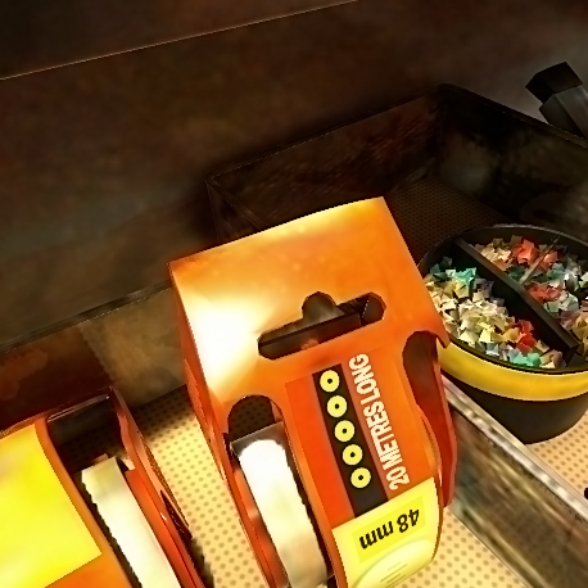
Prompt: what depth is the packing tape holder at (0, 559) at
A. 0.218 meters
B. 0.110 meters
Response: B

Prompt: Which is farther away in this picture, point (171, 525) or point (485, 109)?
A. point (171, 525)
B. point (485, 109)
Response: B

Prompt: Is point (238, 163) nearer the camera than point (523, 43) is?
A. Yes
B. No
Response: A

